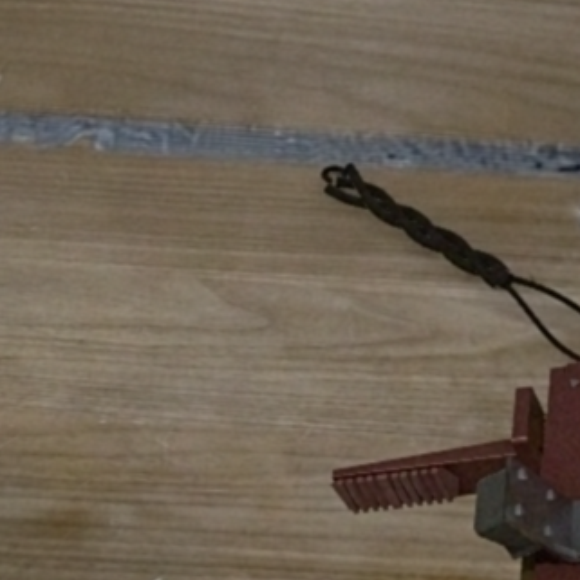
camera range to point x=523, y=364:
160 cm
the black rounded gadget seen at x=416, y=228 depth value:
164 cm
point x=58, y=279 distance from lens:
163 cm
